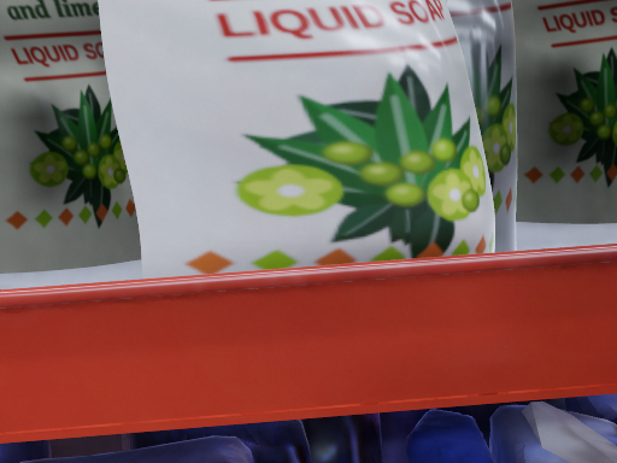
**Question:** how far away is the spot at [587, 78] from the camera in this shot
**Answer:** 46.2cm

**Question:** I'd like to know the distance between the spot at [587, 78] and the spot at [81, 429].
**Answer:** 35.4cm

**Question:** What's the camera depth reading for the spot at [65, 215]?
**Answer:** 44.3cm

